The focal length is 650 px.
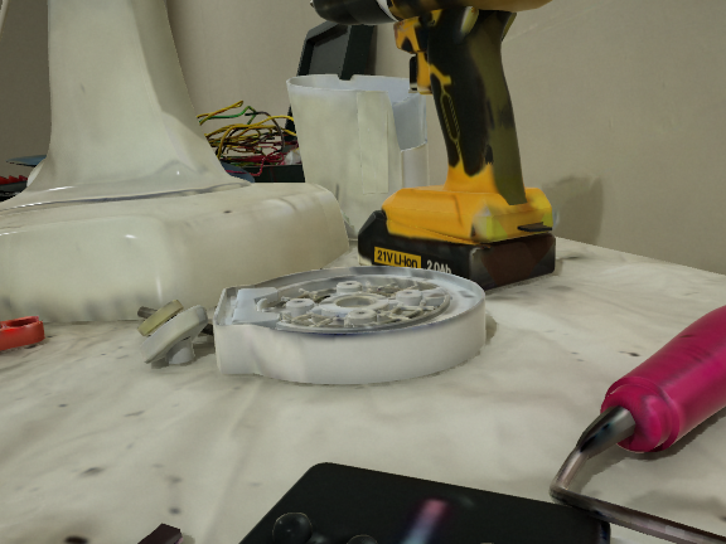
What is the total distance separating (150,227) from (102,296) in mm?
43

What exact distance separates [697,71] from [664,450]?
0.337 meters

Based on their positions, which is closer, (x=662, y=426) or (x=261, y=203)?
(x=662, y=426)

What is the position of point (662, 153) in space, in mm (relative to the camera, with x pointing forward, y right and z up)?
(467, 222, 88)

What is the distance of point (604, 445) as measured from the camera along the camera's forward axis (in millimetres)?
168

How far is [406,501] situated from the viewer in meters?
0.137

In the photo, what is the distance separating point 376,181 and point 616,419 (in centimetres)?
35.9

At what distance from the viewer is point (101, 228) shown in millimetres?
346

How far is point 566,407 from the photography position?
216mm

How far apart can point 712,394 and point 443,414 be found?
0.084 m

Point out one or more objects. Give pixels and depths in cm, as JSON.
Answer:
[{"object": "red socket rail", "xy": [29, 333], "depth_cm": 31.3}, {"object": "tangled wires", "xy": [252, 159], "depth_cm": 95.9}, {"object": "white round motor grille", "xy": [351, 343], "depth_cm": 24.1}]

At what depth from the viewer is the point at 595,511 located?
0.125 metres

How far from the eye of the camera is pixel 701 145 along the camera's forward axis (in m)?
0.432

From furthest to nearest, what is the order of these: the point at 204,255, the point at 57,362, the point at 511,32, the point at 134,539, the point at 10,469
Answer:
the point at 511,32 → the point at 204,255 → the point at 57,362 → the point at 10,469 → the point at 134,539

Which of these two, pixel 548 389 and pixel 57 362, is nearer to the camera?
pixel 548 389

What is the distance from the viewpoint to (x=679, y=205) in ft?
1.499

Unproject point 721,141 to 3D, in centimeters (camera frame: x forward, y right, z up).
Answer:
(41.6, 23.9, 8.7)

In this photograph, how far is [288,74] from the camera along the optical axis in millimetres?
1528
